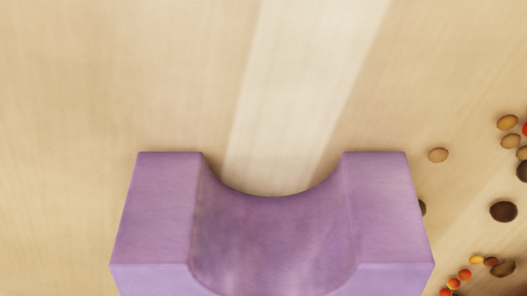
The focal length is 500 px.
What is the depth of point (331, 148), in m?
0.14
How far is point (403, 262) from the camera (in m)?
0.11
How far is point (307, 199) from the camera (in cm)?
14.8
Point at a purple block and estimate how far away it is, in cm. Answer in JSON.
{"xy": [274, 260], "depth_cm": 13.7}
